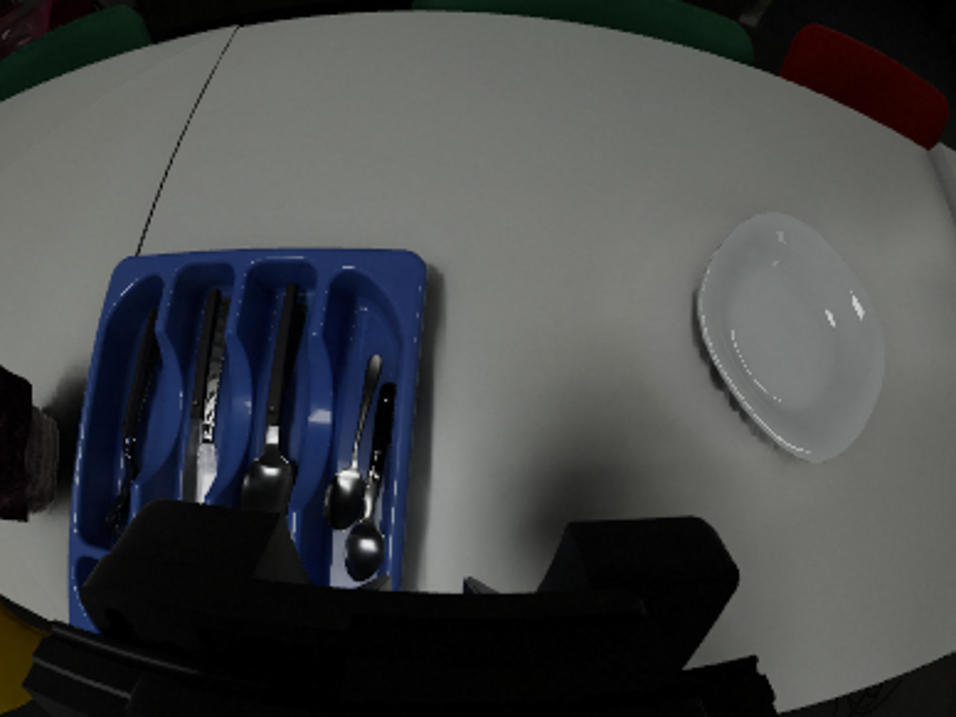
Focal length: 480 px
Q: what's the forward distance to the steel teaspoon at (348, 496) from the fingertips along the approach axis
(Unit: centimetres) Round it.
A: 16 centimeters
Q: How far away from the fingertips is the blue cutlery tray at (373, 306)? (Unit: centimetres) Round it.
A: 26 centimeters
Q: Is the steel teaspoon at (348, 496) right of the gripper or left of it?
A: Left
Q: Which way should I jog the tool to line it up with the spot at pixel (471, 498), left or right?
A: Right
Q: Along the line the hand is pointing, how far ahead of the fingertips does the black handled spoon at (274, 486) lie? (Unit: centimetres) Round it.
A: 16 centimeters
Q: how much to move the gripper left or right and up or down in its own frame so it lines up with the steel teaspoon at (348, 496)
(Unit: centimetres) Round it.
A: 6 centimeters left, then 9 centimeters down
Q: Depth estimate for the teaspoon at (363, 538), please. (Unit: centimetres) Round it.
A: 34 centimeters
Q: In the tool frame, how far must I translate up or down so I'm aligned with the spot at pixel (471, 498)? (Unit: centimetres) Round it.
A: 10 centimeters down
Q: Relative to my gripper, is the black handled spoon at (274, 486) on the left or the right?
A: Left
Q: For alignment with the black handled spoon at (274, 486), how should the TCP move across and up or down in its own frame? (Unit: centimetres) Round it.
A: 12 centimeters left, then 9 centimeters down
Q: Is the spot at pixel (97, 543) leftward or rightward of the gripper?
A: Left
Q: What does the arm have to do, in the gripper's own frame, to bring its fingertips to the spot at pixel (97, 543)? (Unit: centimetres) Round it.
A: 28 centimeters left, then 12 centimeters down, then 11 centimeters forward
